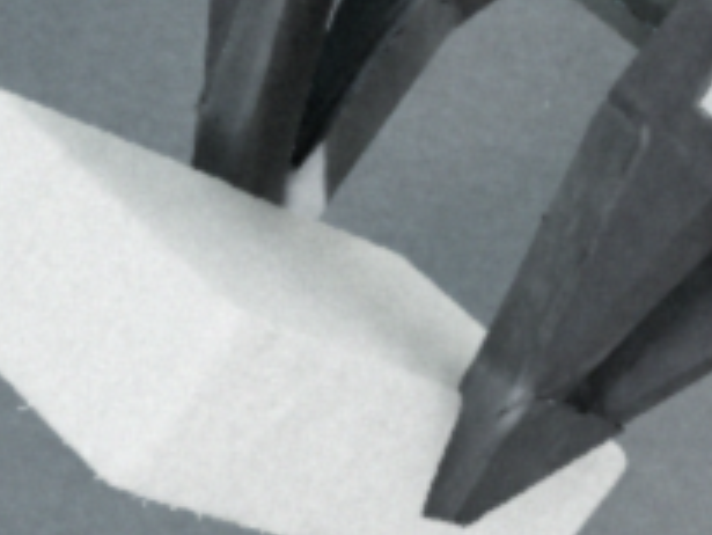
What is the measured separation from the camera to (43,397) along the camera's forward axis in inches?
19.92

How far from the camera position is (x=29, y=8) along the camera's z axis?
2.765 ft

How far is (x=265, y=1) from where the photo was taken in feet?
1.830

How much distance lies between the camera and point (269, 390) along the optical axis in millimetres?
505

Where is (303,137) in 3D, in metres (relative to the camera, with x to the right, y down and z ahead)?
(-0.008, -0.020, 0.581)

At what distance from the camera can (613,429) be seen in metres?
0.547

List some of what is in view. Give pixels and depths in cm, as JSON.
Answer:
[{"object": "white sponge", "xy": [342, 383], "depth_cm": 51.5}]

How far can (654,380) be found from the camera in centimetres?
54.3

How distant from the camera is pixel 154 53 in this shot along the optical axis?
32.77 inches

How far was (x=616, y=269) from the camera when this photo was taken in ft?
1.686
